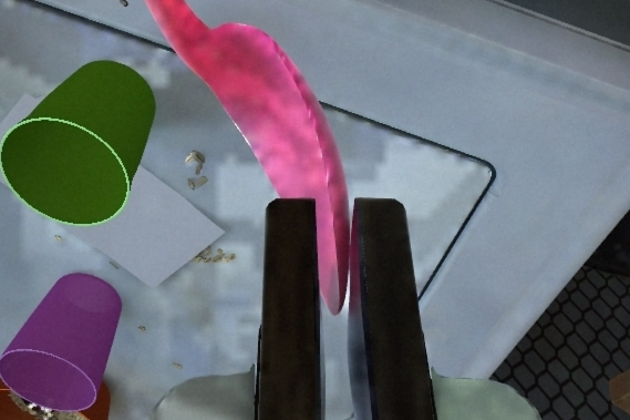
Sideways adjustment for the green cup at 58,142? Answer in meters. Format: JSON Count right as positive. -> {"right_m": -0.160}
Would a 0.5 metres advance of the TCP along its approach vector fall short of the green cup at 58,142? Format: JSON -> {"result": false}
